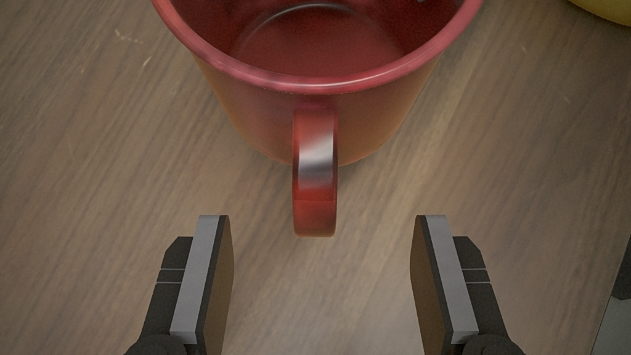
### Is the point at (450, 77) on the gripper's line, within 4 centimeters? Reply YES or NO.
NO

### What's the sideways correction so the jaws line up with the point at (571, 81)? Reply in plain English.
Taken left-right from the claw, the point at (571, 81) is located 14.2 centimeters to the right.

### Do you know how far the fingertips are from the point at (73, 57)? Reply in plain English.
Straight-line range from the fingertips to the point at (73, 57): 24.9 centimeters.

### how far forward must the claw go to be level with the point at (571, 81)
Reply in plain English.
Ignoring sideways offset, the point at (571, 81) is ahead of the fingertips along the gripper's pointing direction by 19.0 centimeters.

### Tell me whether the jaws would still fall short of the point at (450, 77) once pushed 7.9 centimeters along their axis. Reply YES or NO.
YES

